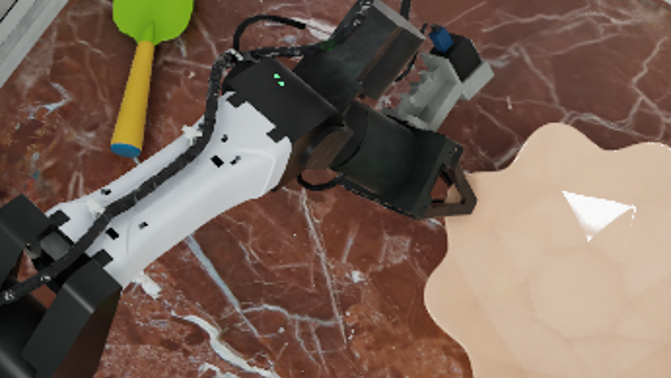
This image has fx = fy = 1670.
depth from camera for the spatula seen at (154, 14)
1.50 m
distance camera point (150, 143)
1.48 m
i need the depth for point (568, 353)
1.37 m
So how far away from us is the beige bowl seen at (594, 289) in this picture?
1.39 m
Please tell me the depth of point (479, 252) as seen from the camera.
1.38 m
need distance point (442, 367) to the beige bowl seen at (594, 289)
0.14 m
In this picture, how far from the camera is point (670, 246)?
1.37 m
